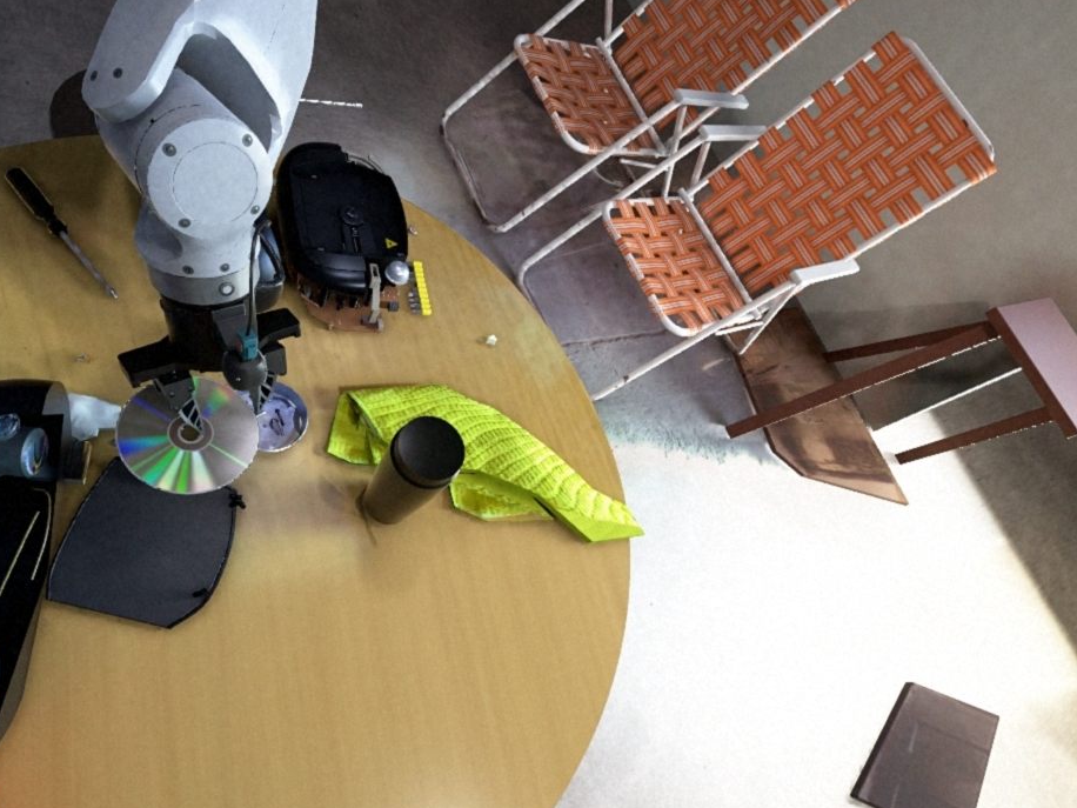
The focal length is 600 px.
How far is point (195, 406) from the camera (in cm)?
51.8
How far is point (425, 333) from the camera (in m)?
0.822
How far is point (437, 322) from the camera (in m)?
0.839
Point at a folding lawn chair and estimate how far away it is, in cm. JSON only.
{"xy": [962, 132], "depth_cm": 154.6}
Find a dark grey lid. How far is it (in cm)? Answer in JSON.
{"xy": [168, 551], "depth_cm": 58.7}
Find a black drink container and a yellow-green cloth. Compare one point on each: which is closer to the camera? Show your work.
Black drink container: at (440, 454), depth ~ 56.4 cm
Yellow-green cloth: at (369, 416), depth ~ 71.3 cm
Compare the depths: 56.4 < 71.3
Answer: black drink container
